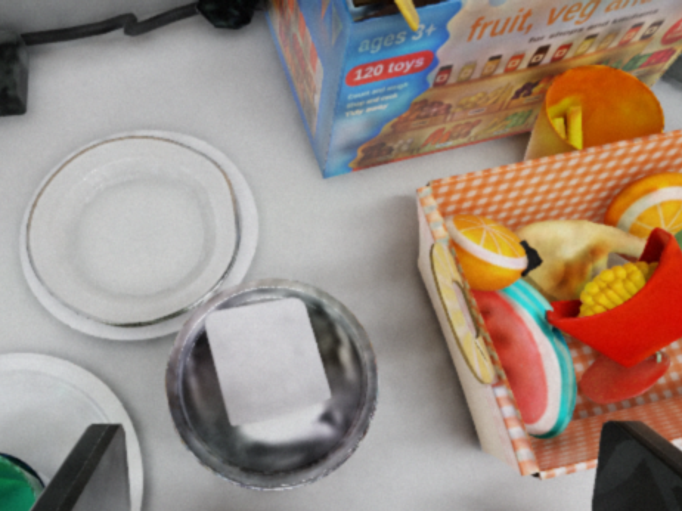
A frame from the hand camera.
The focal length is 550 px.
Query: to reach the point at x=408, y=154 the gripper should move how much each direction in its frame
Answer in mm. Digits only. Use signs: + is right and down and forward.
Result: [90, -53, 358]
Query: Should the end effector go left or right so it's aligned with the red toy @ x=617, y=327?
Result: right
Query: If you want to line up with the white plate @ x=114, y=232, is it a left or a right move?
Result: left
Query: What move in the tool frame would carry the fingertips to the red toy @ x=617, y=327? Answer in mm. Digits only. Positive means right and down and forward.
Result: [192, 48, 218]
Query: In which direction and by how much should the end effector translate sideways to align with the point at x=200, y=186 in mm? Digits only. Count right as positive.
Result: -76
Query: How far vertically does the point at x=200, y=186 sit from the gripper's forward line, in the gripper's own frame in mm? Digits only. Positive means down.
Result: -29
